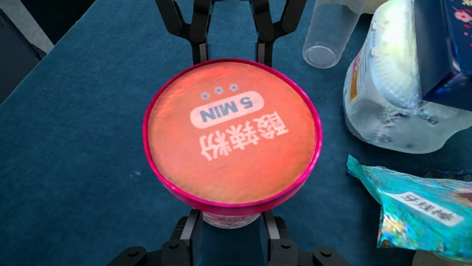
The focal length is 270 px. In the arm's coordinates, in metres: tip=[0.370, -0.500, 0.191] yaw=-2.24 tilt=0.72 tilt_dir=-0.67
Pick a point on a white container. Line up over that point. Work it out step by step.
White container: at (375, 81)
Going straight down, the gripper lands at: (233, 248)
Gap right in the picture ≈ 0.132 m
Gap up in the picture ≈ 0.130 m
Picture right, in the arm's axes = (cos(yaw), sin(yaw)) = (cos(-2.24), sin(-2.24)) = (-0.620, -0.784)
Picture up, in the arm's axes = (-sin(yaw), cos(yaw)) = (0.784, -0.620)
Move = gap right × picture right + gap up × picture up = 0.132 × (-0.620, -0.784) + 0.130 × (0.784, -0.620) = (0.020, -0.184) m
Target = tip + move = (0.370, -0.500) + (0.020, -0.184) = (0.390, -0.684) m
Distance to move = √(0.020² + (-0.184)²) = 0.185 m
Lined up before the move (within 0.02 m)? 0.185 ≥ 0.02, so no
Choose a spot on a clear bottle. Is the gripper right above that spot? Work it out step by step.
Clear bottle: at (327, 53)
Going straight down, the gripper lands at: (233, 248)
Gap right in the picture ≈ 0.126 m
Gap up in the picture ≈ 0.240 m
Picture right, in the arm's axes = (cos(yaw), sin(yaw)) = (cos(-2.24), sin(-2.24)) = (-0.620, -0.784)
Picture up, in the arm's axes = (-sin(yaw), cos(yaw)) = (0.784, -0.620)
Move = gap right × picture right + gap up × picture up = 0.126 × (-0.620, -0.784) + 0.240 × (0.784, -0.620) = (0.110, -0.248) m
Target = tip + move = (0.370, -0.500) + (0.110, -0.248) = (0.480, -0.748) m
Distance to move = √(0.110² + (-0.248)²) = 0.271 m
Lined up (within 0.02 m)? 0.271 ≥ 0.02, so no
